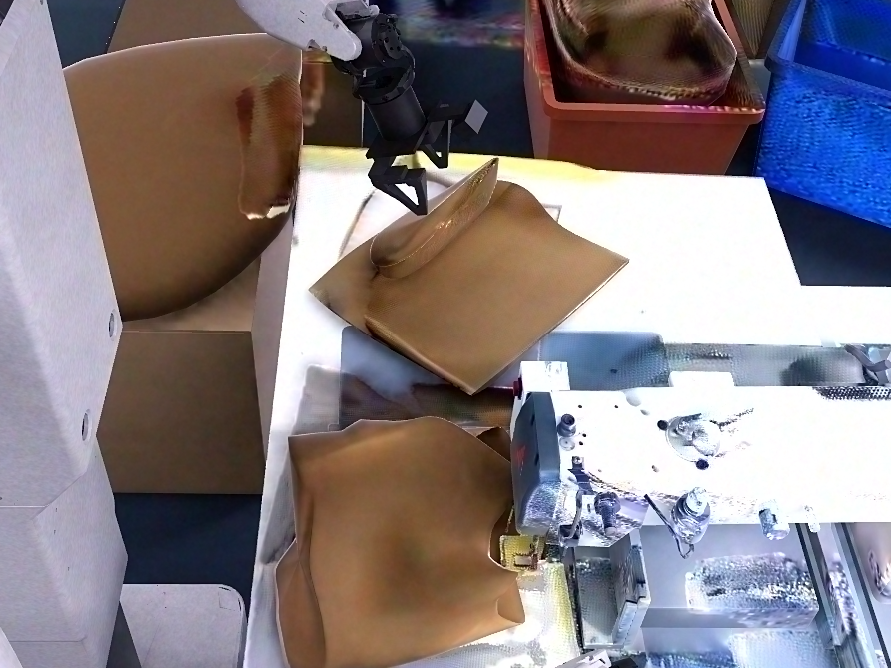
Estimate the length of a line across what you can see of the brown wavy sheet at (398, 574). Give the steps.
Real size ≈ 24.9 cm
Opposite edges: (386, 420), (405, 663)
Size in pixels = √((405 − 386)² + (663 − 420)²) = 244 px
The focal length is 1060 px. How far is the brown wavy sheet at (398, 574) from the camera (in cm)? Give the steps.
Distance = focal length × real size ÷ size in pixels = 1060 × 24.9 ÷ 244 = 108.2 cm
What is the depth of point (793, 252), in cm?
281.6
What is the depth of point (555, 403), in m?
1.10
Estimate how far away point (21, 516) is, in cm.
101.0
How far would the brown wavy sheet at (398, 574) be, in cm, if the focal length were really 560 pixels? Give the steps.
Distance = focal length × real size ÷ size in pixels = 560 × 24.9 ÷ 244 = 57.1 cm
